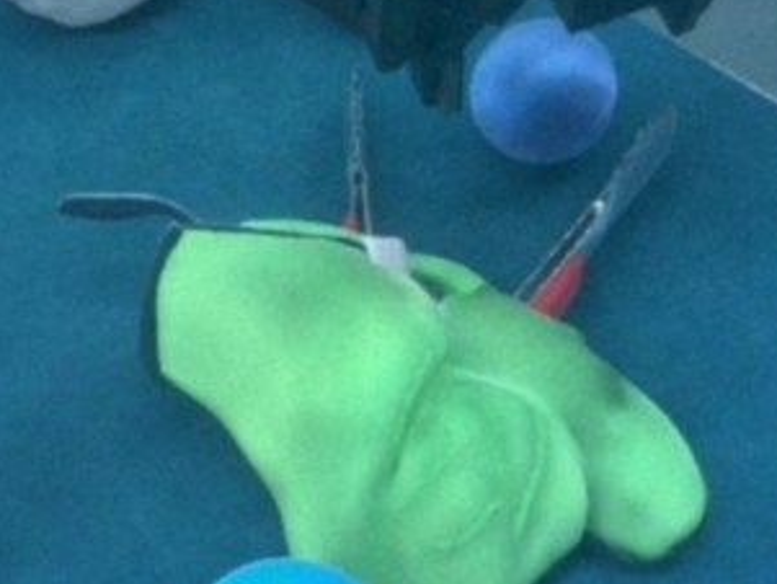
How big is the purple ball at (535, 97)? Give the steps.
Real size ≈ 5.9 cm
Opposite edges: (490, 143), (594, 39)
Size in pixels = √((594 - 490)² + (143 - 39)²) = 147 px
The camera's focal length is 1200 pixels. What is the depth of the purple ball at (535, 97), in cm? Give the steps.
Depth = focal length × real size / size in pixels = 1200 × 5.9 / 147 = 48.2 cm
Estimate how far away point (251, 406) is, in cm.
38.2
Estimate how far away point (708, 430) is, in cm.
41.8
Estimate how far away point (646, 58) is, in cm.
58.2
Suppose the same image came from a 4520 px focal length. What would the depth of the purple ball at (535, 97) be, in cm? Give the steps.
Depth = focal length × real size / size in pixels = 4520 × 5.9 / 147 = 181.4 cm
